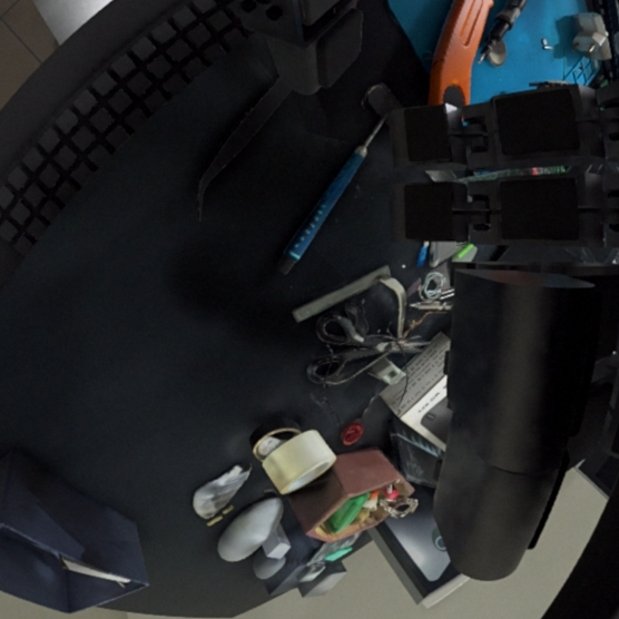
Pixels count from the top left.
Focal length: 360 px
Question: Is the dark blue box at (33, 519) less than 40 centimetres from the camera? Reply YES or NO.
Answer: YES

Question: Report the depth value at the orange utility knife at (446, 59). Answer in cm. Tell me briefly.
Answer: Measured from the camera, the orange utility knife at (446, 59) is 17.6 centimetres away.

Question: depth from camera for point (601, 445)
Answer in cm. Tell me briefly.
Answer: The camera sees point (601, 445) at a depth of 7.9 centimetres.

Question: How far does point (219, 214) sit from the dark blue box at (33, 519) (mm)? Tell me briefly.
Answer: Measured point to point, the dark blue box at (33, 519) and point (219, 214) are 248 millimetres apart.

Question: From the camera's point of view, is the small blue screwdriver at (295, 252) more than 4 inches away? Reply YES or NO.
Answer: YES

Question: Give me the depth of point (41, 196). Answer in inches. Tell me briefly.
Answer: The camera sees point (41, 196) at a depth of 8.2 inches.

